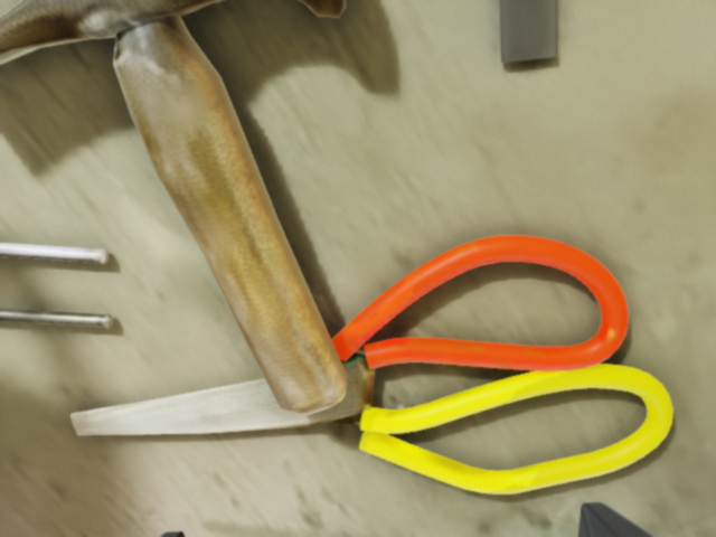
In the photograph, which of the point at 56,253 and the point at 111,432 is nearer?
the point at 56,253

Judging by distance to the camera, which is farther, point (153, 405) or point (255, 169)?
point (153, 405)

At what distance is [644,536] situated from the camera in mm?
87

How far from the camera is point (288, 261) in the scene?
0.21 metres

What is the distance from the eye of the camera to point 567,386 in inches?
9.63

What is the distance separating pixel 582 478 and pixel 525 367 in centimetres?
5.5

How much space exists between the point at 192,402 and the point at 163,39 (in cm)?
12.7

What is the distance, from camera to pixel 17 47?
0.19 metres

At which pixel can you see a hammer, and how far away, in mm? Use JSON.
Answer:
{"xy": [229, 191], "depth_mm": 197}

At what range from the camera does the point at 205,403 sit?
0.25 metres

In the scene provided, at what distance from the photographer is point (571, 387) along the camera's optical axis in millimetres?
245

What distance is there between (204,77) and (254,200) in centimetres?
3.7

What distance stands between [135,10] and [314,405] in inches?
5.04

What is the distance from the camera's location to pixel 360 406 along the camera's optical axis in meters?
0.25

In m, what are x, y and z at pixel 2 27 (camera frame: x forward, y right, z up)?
(0.183, -0.095, 0.064)

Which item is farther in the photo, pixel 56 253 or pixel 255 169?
pixel 56 253

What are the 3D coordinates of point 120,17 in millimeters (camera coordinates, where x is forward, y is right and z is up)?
(181, -63, 66)

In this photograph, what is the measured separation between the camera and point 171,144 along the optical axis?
19.1cm

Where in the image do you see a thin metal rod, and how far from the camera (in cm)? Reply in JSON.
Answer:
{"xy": [9, 318], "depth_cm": 23.5}

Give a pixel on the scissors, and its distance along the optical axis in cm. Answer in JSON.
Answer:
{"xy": [218, 402], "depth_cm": 24.9}
